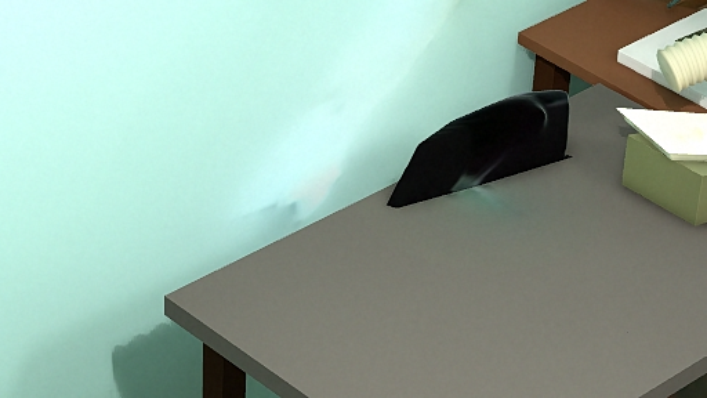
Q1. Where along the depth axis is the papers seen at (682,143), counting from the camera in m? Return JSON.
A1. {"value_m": 3.25}

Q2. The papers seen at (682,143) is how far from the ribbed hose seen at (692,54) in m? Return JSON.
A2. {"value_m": 0.14}

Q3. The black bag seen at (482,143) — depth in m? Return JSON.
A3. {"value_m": 3.32}

